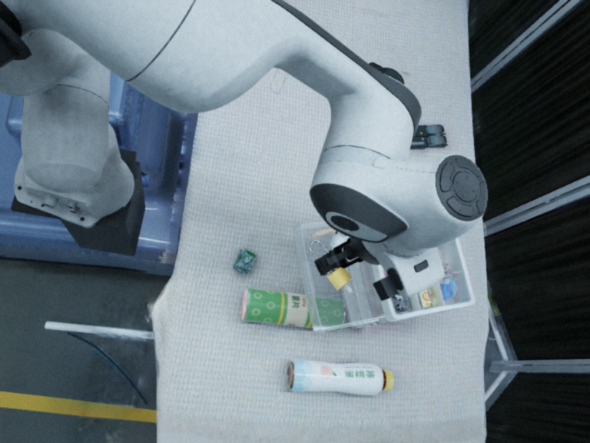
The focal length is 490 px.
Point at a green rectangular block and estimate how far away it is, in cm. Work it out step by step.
Position in the image: (245, 257)
Endpoints: (240, 271), (249, 251)
Size in the image = sqrt((249 - 240)^2 + (271 - 251)^2) = 22 px
True size: about 4.8 cm
Distance from the camera = focal length * true size / size in the image = 490 * 4.8 / 22 = 106.9 cm
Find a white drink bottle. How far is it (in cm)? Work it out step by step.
Position in the image: (365, 378)
Endpoints: (287, 374), (385, 379)
Size in the image = sqrt((385 - 287)^2 + (379 - 374)^2) = 98 px
True size: about 20.1 cm
Distance from the camera = focal length * true size / size in the image = 490 * 20.1 / 98 = 100.5 cm
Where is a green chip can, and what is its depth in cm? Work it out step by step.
Position in the image: (284, 302)
Endpoints: (279, 324), (282, 292)
Size in the image = sqrt((282 - 279)^2 + (324 - 292)^2) = 32 px
True size: about 6.5 cm
Distance from the camera = focal length * true size / size in the image = 490 * 6.5 / 32 = 99.5 cm
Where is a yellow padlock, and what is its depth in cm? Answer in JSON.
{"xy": [334, 278], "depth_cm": 93.6}
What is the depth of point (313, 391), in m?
0.975
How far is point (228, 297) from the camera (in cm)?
101.9
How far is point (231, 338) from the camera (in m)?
0.998
